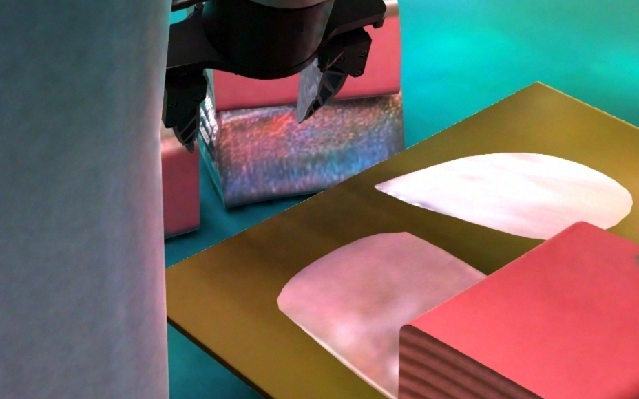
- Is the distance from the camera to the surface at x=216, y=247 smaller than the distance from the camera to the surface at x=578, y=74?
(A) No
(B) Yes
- (B)
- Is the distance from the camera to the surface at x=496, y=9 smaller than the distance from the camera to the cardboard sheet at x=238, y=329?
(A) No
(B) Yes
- (A)
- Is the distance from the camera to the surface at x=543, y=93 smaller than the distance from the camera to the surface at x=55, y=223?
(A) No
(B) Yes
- (A)
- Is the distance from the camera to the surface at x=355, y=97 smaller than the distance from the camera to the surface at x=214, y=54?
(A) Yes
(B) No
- (B)
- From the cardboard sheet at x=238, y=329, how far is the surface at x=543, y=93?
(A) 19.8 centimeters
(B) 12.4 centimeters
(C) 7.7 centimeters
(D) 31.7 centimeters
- (D)
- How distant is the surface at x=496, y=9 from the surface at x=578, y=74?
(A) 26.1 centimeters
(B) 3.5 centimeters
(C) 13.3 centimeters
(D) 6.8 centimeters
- (C)
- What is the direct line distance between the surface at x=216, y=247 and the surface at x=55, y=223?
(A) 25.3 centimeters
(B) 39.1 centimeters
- (B)
